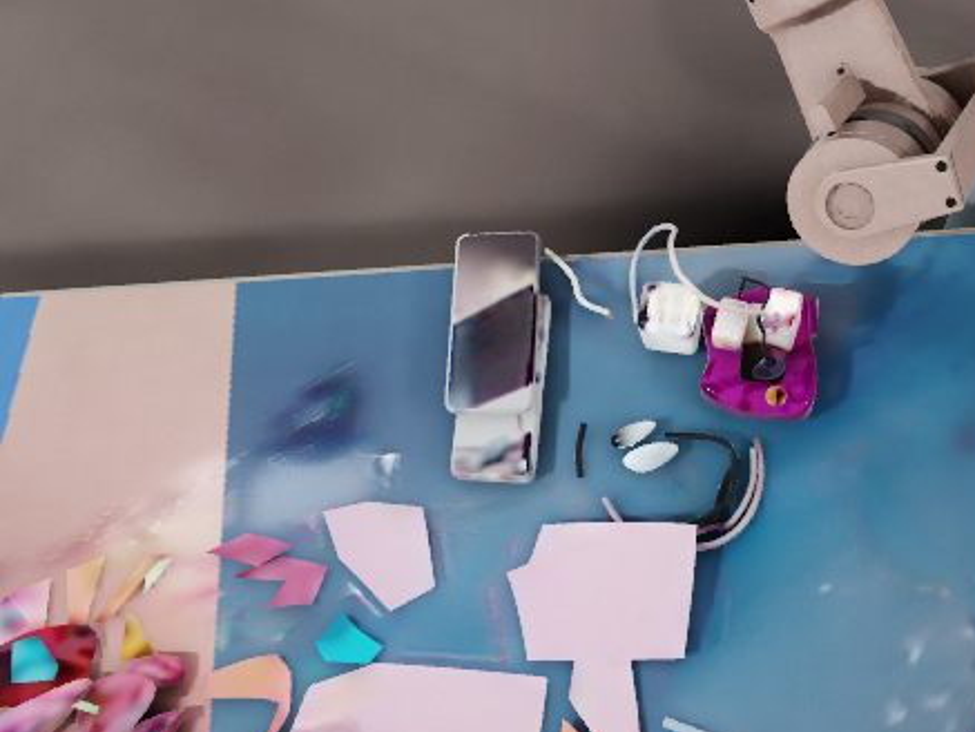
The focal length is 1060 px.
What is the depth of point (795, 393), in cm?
82.1
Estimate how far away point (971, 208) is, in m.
1.170
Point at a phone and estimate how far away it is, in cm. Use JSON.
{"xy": [489, 300], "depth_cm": 89.5}
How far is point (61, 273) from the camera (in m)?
1.901
